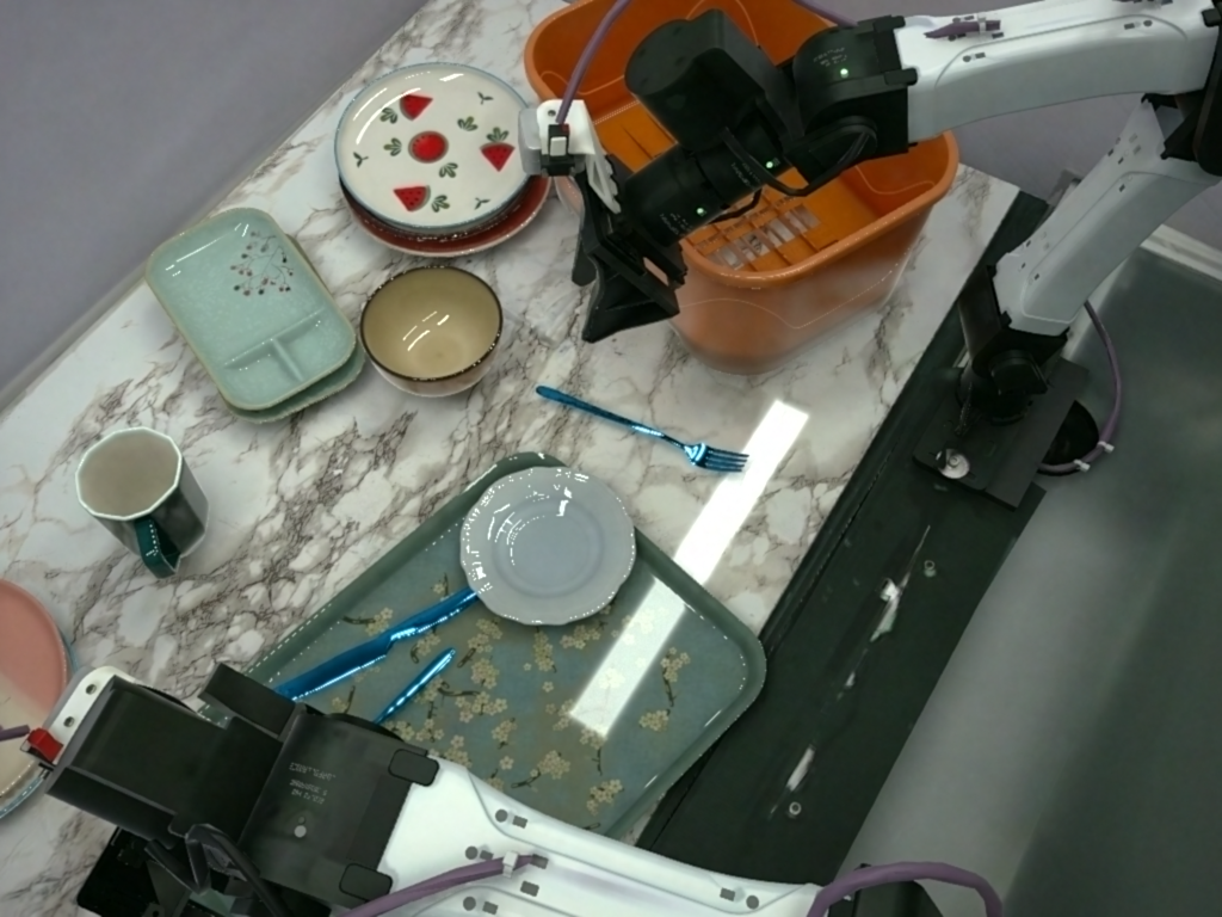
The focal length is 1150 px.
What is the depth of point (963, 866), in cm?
86.9
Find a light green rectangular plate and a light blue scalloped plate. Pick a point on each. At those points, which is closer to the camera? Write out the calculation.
Light green rectangular plate: pixel (258, 342), depth: about 109.2 cm
Light blue scalloped plate: pixel (568, 557), depth: about 98.5 cm
Comparison: 98.5 < 109.2
Closer to the camera: light blue scalloped plate
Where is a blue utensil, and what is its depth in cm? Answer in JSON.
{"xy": [306, 685], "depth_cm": 93.8}
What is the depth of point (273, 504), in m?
1.031
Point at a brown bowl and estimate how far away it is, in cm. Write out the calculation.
Pixel: (450, 318)
Edge pixels: (359, 330), (503, 330)
Size in the image = 503 - 359 = 144 px
True size: about 13.1 cm
Depth = focal length * true size / size in the image = 1150 * 13.1 / 144 = 104.6 cm
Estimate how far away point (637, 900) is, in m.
0.440
